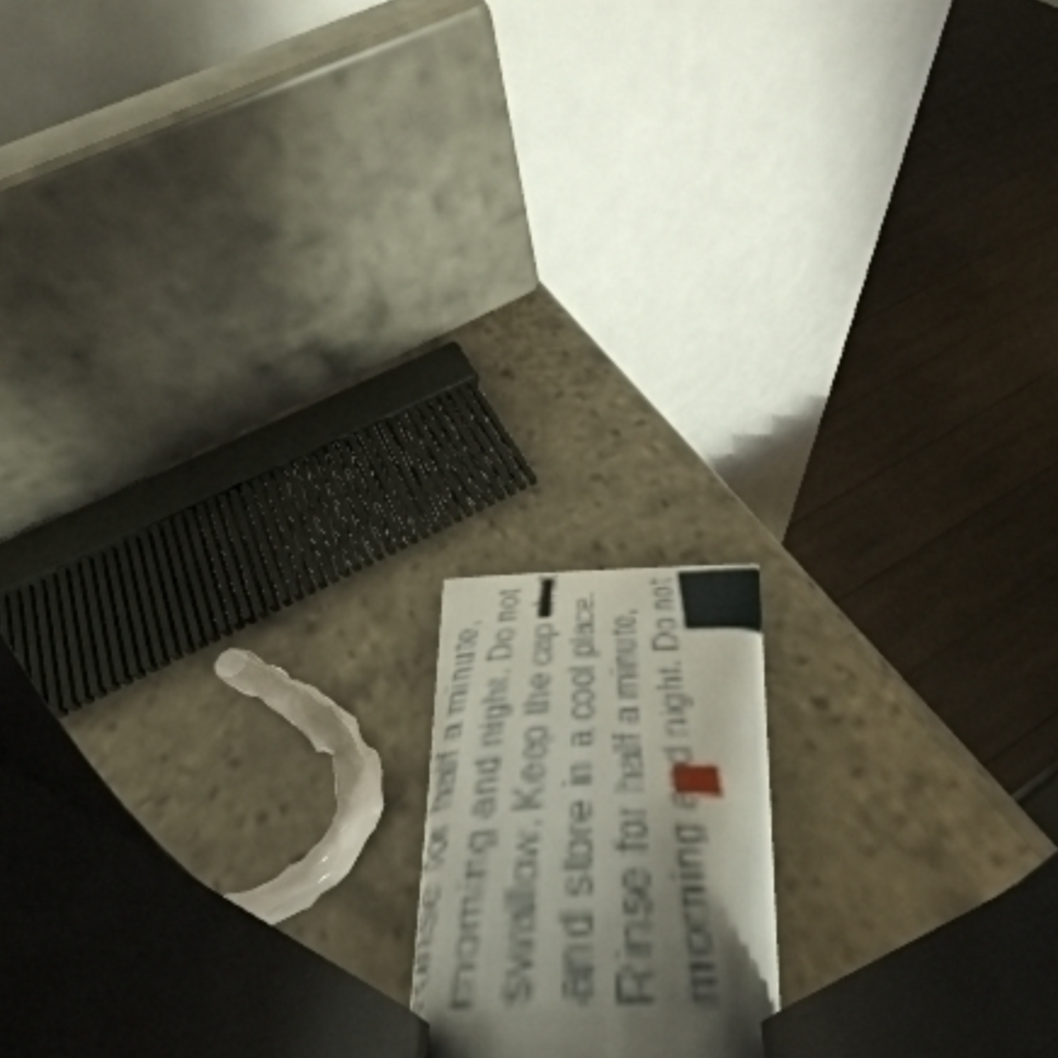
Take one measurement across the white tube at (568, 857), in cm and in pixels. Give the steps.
Physical size ≈ 4.8 cm
Opposite edges: (422, 857), (771, 857)
Apparent size = 771 - 422 = 349 px
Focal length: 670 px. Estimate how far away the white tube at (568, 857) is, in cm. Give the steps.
Distance = focal length · physical size / apparent size = 670 · 4.8 / 349 = 9.2 cm
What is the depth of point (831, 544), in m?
1.12
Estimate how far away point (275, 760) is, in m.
0.15
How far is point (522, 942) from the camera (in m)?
0.08
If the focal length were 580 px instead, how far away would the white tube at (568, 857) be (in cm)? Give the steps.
Distance = focal length · physical size / apparent size = 580 · 4.8 / 349 = 8.0 cm
